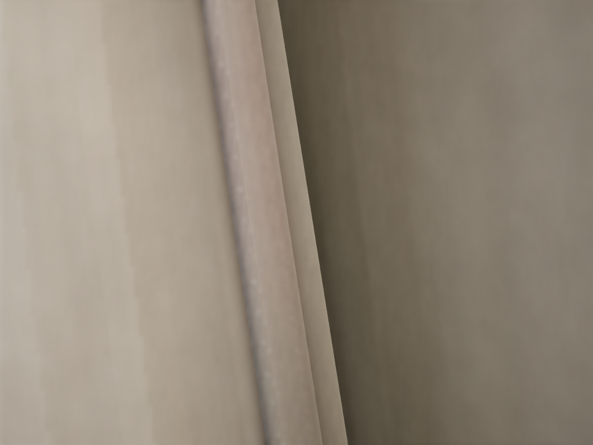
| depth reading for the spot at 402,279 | 7.6 cm |
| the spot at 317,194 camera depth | 9.8 cm |
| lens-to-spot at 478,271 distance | 6.4 cm |
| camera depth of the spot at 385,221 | 7.9 cm |
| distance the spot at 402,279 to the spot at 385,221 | 0.9 cm |
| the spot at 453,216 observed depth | 6.7 cm |
